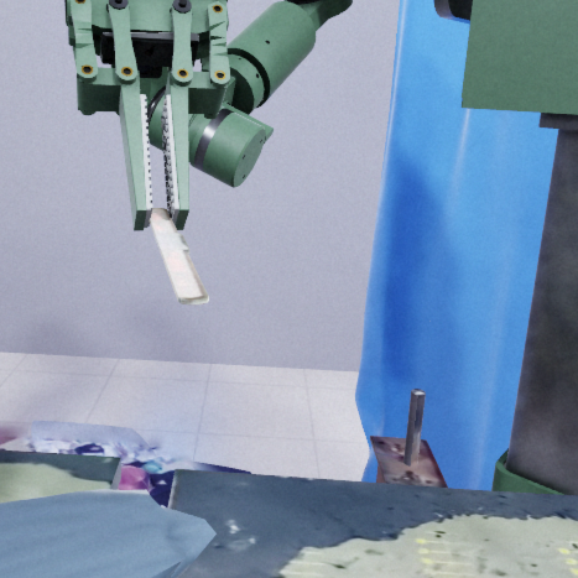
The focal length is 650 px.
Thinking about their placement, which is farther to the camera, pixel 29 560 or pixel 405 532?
pixel 405 532

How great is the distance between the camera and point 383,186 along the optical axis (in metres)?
1.17

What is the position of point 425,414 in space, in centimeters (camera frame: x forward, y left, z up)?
(143.2, -28.5, -26.2)

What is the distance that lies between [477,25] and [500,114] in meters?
0.77

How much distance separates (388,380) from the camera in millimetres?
1354

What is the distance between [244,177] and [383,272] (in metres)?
0.65

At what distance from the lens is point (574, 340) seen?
659 mm

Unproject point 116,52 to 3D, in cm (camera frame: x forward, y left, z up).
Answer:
(32.2, 8.9, 12.3)

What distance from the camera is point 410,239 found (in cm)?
125.8

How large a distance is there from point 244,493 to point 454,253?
0.92m

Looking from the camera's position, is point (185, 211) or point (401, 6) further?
point (401, 6)

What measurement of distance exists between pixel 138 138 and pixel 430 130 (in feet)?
3.14

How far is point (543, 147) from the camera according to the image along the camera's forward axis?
1503mm

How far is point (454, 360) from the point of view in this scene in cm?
146.2

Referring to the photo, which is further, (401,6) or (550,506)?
(401,6)

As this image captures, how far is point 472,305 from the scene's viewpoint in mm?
1452

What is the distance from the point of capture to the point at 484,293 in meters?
1.48

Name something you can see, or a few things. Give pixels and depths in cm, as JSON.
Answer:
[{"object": "wooden stick", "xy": [191, 282], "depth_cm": 23.8}]
